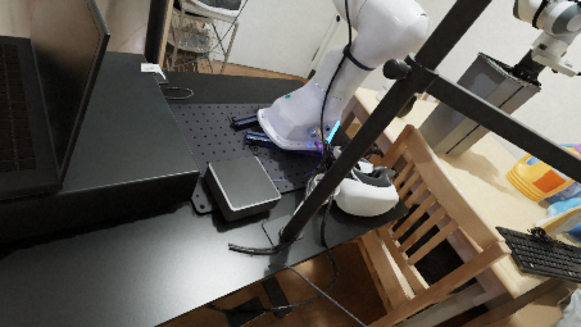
- front-most of the headset at (376, 198), the small computer at (243, 180): the small computer
- viewer distance to the spot at (1, 112): 41.6 centimeters
- the spot at (443, 125) camera distance: 110.7 centimeters
- true distance the spot at (443, 125) to the laptop at (17, 100): 117.6 centimeters
- the shoe rack at (199, 10) distance from viewpoint: 150.1 centimeters
- depth to the spot at (275, 116): 74.0 centimeters
